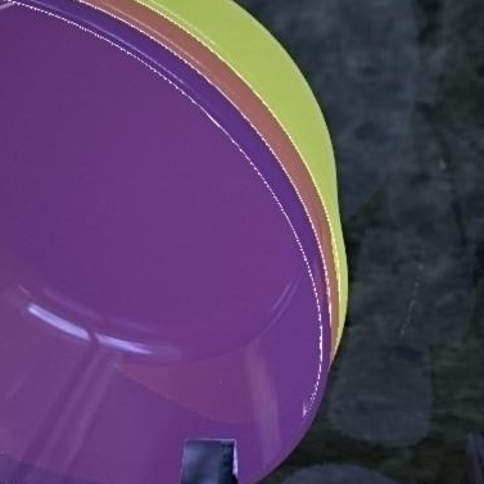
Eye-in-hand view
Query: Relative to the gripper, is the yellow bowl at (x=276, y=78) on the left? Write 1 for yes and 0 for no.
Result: 1
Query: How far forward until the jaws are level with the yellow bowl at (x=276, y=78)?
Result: Roughly 0.059 m.
